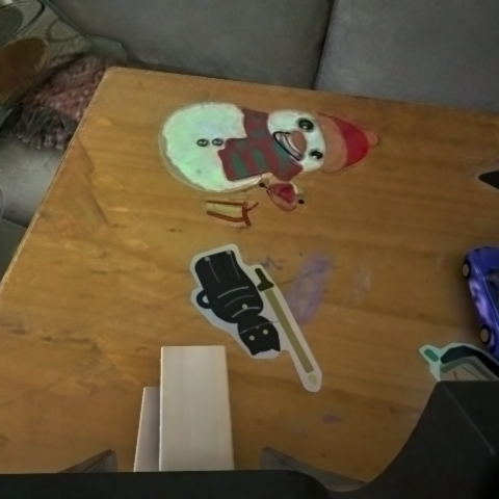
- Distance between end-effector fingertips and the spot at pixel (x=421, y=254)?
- 7.9 in
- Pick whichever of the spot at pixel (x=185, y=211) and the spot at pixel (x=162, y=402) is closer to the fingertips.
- the spot at pixel (x=162, y=402)
